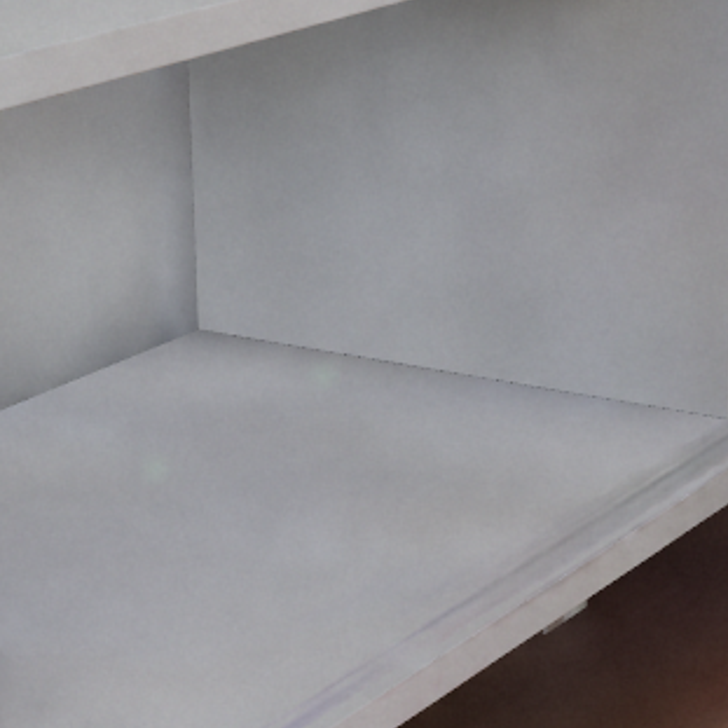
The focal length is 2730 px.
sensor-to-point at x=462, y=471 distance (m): 1.14
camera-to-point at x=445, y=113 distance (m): 1.24
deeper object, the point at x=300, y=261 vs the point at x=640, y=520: point at x=300, y=261
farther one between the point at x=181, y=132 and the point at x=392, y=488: point at x=181, y=132
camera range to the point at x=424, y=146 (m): 1.25
